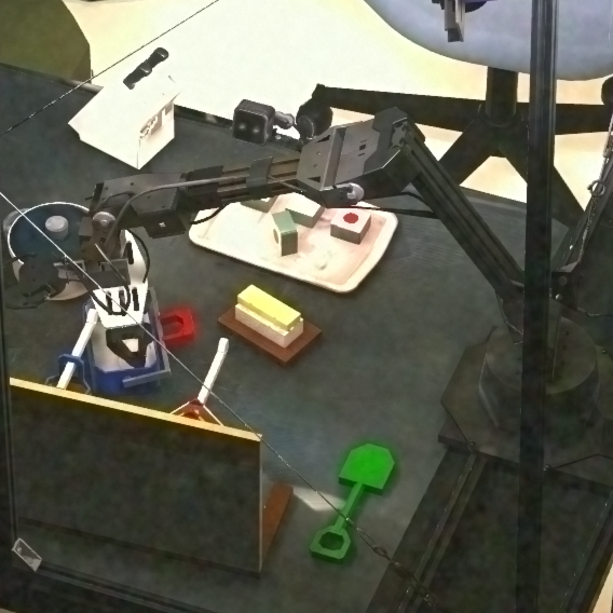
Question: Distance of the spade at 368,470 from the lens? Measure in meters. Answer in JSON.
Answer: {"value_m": 4.39}

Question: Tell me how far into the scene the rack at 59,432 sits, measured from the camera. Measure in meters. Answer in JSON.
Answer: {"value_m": 4.21}

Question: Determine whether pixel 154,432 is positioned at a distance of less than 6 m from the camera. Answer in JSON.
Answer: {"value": true}

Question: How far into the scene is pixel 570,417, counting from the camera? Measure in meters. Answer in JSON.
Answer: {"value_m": 4.39}

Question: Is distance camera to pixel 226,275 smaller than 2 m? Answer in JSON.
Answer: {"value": false}

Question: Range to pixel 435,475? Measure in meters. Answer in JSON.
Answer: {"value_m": 4.40}

